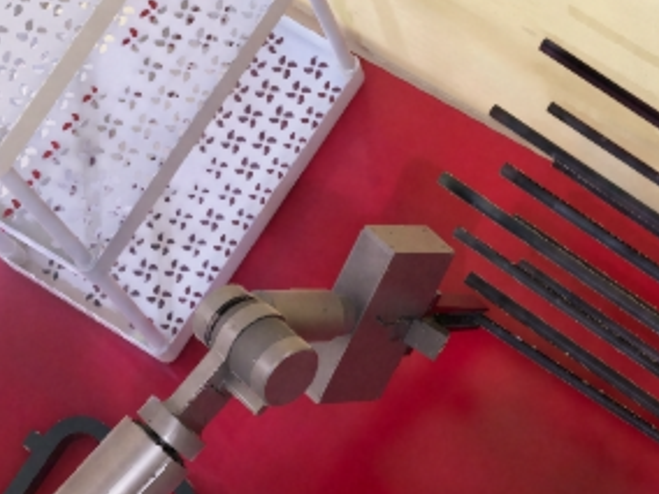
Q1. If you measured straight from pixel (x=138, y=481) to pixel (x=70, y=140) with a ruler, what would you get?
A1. 0.33 m

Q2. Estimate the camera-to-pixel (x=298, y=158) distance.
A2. 2.45 m

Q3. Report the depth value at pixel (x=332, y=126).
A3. 2.49 m

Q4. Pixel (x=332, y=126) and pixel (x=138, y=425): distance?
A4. 0.47 m

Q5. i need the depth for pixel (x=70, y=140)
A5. 2.23 m

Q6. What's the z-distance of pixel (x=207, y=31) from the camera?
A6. 2.24 m

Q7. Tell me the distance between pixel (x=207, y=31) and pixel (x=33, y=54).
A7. 0.31 m

